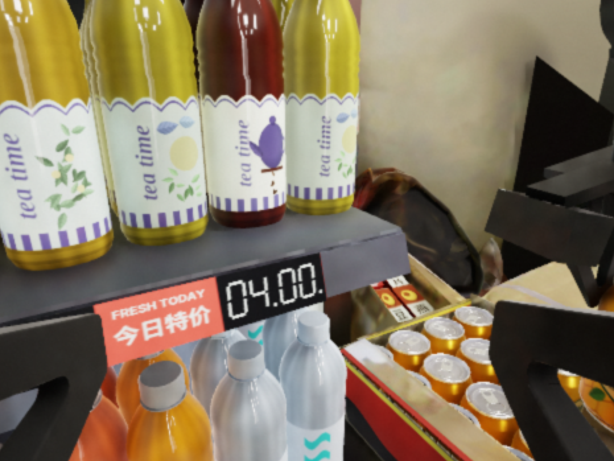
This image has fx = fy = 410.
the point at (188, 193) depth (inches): 10.4
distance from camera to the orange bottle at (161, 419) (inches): 11.4
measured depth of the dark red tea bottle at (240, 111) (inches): 10.6
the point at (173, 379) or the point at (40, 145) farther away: point at (173, 379)
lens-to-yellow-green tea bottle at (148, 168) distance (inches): 9.7
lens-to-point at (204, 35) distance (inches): 10.3
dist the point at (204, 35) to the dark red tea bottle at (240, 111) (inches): 2.1
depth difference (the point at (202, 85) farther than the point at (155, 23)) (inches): 2.0
